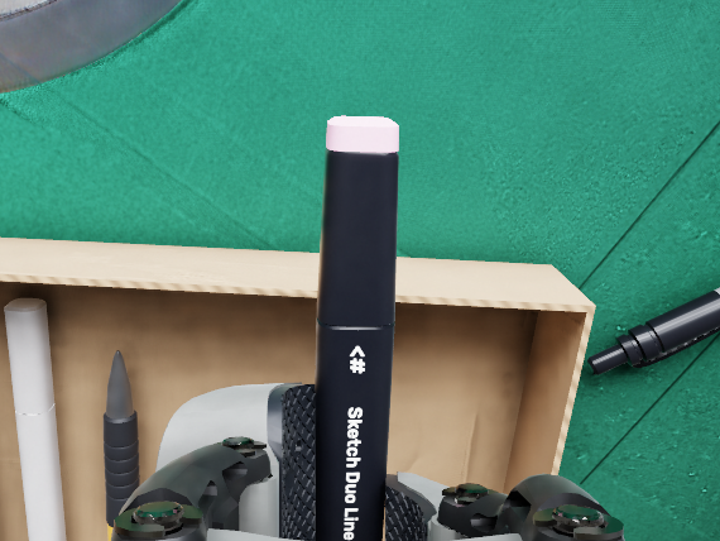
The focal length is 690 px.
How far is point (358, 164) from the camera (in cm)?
11.9
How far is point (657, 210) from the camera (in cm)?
22.1
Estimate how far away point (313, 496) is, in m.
0.134
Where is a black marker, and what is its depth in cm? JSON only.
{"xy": [364, 296], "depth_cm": 12.6}
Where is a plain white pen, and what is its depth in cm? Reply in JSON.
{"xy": [25, 364], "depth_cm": 22.4}
